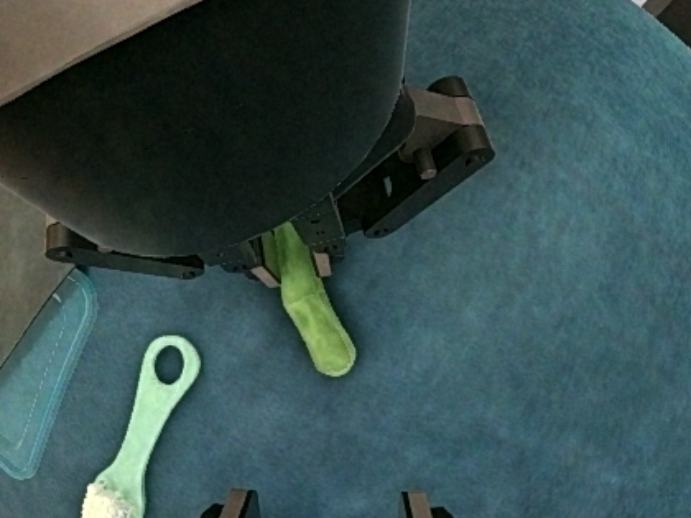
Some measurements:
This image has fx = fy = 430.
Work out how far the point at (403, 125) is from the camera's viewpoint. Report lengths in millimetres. Its depth is about 90 millimetres.
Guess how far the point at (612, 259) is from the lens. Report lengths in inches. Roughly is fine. The depth is 8 inches.
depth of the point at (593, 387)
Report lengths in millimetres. Maybe 196 millimetres.
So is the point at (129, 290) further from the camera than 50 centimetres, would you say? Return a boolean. False
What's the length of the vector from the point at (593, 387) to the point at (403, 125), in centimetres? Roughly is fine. Best guess: 19 centimetres.
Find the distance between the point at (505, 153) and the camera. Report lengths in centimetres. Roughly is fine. It's about 21 centimetres away.
